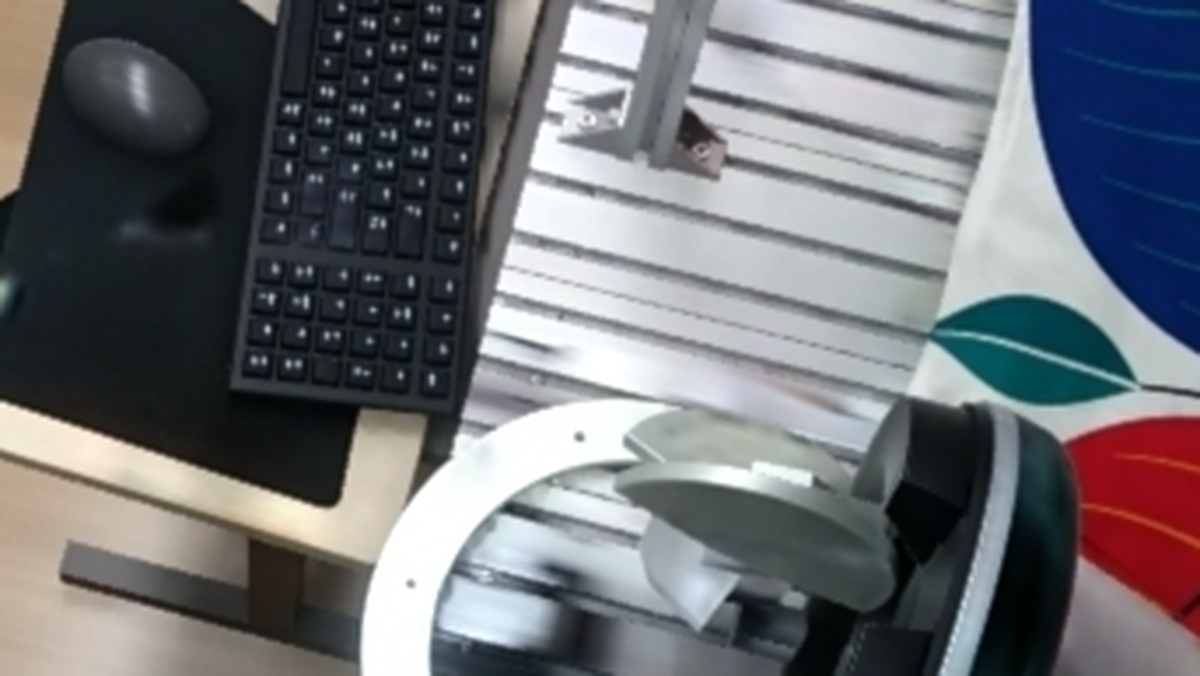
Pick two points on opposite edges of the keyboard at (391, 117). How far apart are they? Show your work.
Actual span: about 12.6 cm
Edges: (266, 103), (482, 128)
Apparent span = sqrt((482 - 266)^2 + (128 - 103)^2) = 217 px
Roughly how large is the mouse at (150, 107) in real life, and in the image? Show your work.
Actual span: about 9.6 cm
Edges: (70, 54), (206, 145)
Apparent span = sqrt((206 - 70)^2 + (145 - 54)^2) = 164 px
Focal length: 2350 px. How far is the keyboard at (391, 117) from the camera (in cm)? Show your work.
Distance = focal length * actual span / apparent span = 2350 * 12.6 / 217 = 136.5 cm
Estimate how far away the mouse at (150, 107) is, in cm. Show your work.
Distance = focal length * actual span / apparent span = 2350 * 9.6 / 164 = 137.6 cm
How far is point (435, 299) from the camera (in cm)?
131.4
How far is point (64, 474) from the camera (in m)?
1.31
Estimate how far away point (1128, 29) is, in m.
1.39
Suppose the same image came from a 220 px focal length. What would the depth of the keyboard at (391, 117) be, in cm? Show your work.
Distance = focal length * actual span / apparent span = 220 * 12.6 / 217 = 12.8 cm
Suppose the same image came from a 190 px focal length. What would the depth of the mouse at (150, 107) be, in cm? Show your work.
Distance = focal length * actual span / apparent span = 190 * 9.6 / 164 = 11.1 cm
